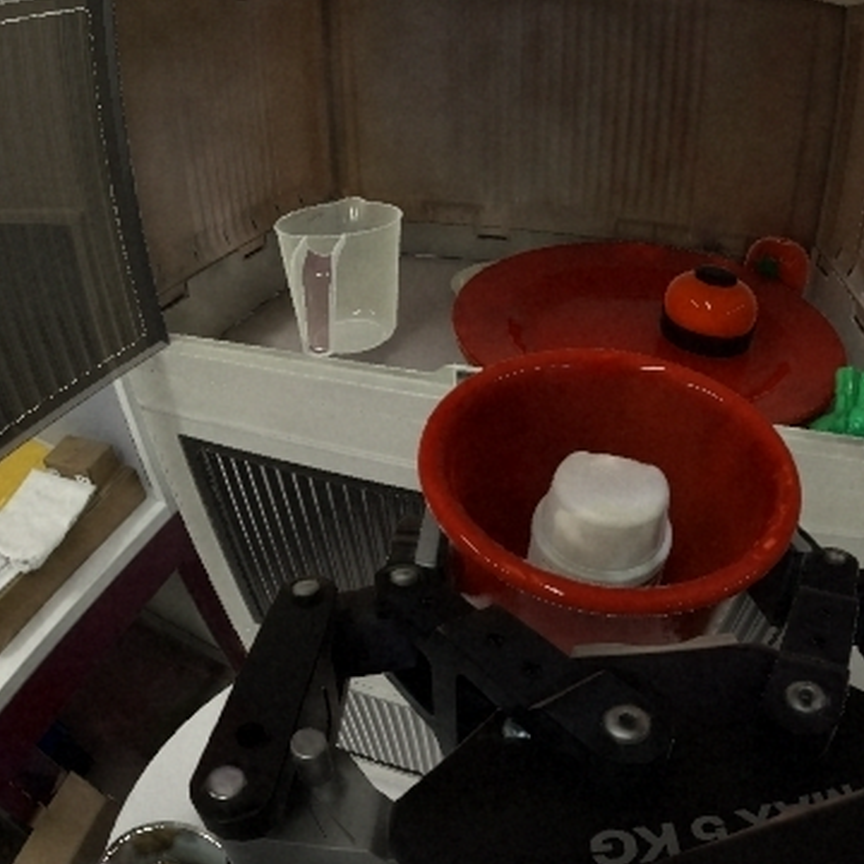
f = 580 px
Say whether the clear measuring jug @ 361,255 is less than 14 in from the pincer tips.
Yes.
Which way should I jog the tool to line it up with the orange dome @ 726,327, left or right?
Right.
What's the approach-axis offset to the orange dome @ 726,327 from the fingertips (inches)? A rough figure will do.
7 in.
